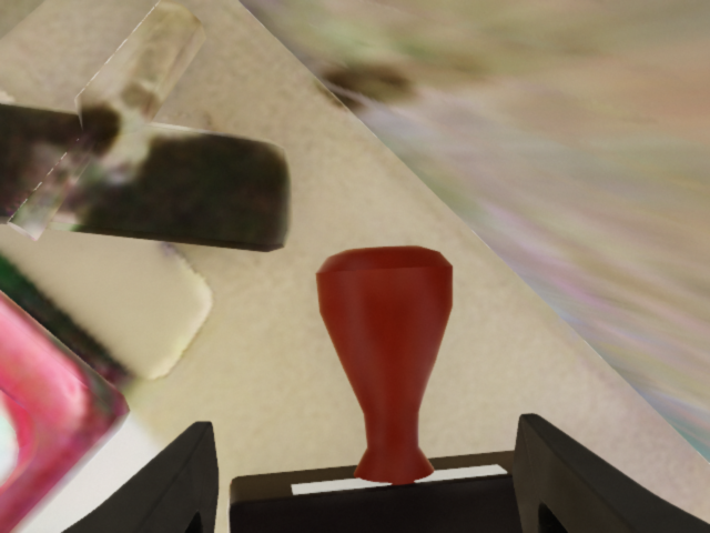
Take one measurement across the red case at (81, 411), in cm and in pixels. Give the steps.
Physical size ≈ 2.1 cm
Opposite edges: (26, 411), (130, 411)
Apparent size = 130 − 26 = 104 px
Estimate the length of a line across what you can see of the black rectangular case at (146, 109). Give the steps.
Physical size ≈ 5.2 cm
Opposite edges: (146, 15), (146, 239)
Apparent size = 239 − 15 = 224 px
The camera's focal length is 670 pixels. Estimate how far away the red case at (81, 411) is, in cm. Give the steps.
Depth = focal length × physical size / apparent size = 670 × 2.1 / 104 = 13.5 cm
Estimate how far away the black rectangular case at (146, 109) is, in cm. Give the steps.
Depth = focal length × physical size / apparent size = 670 × 5.2 / 224 = 15.6 cm
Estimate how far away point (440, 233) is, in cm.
17.6
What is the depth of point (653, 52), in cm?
7.9
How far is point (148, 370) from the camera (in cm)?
16.1
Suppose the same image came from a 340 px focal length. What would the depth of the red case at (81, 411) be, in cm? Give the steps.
Depth = focal length × physical size / apparent size = 340 × 2.1 / 104 = 6.9 cm
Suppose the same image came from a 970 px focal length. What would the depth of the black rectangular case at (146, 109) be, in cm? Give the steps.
Depth = focal length × physical size / apparent size = 970 × 5.2 / 224 = 22.5 cm
